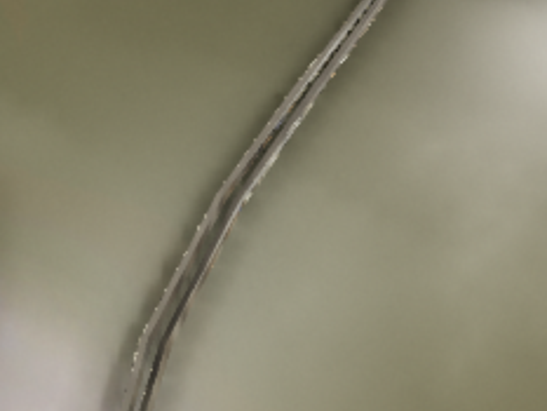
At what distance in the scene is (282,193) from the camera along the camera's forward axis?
1.374 feet

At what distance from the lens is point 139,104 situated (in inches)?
16.01

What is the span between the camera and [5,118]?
1.235 feet

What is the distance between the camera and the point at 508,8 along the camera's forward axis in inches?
21.10

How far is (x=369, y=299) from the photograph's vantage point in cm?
41.4

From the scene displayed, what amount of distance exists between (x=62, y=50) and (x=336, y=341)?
0.516 feet

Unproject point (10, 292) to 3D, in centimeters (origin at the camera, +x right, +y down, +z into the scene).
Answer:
(-9.1, 3.0, 34.6)

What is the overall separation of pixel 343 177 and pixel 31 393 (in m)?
0.169

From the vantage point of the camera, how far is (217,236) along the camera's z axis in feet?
1.237

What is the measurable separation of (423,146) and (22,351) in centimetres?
21.2

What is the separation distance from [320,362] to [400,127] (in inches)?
4.95

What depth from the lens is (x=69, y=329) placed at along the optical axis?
35.0 centimetres

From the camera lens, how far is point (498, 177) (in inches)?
18.83

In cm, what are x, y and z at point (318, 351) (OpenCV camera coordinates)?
(1.7, 5.6, 39.2)

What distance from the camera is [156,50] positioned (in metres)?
0.423

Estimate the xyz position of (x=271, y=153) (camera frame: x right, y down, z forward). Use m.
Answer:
(-0.001, -0.020, 0.405)
